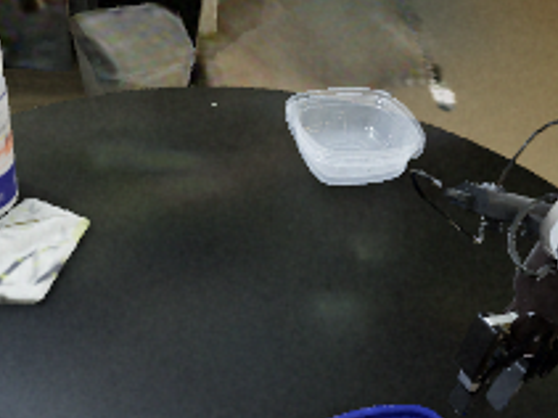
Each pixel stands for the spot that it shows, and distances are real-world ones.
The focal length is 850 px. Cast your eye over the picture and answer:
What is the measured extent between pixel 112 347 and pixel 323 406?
0.741ft

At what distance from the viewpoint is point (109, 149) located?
46.02 inches

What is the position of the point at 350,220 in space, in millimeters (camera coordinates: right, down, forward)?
(94, 16, 1095)

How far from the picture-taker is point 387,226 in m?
1.09

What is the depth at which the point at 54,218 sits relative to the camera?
3.318ft

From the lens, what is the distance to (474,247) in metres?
1.07

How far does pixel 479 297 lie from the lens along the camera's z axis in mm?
1002

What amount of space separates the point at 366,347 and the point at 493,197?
27.4cm

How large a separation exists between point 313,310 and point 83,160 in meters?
0.39

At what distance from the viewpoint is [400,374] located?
2.944 ft

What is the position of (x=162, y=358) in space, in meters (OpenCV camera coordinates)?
(-0.118, 0.153, 0.889)

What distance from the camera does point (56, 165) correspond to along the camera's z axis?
1.13 metres

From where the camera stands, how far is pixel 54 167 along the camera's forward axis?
112.5 cm

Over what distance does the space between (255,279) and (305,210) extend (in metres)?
0.15

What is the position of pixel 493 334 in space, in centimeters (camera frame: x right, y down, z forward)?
(17.9, 10.5, 69.6)

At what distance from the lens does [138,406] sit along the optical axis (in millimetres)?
840
